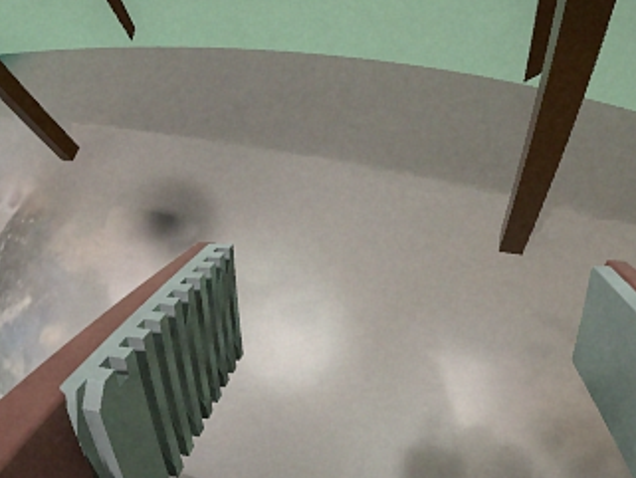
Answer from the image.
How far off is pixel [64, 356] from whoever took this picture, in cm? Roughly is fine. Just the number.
4
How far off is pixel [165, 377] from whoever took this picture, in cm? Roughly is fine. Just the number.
5
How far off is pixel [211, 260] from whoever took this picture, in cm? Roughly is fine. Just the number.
7
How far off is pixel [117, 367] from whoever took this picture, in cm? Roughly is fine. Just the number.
4
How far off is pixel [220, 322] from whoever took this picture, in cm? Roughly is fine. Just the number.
7
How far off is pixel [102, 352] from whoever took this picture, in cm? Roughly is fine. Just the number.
4
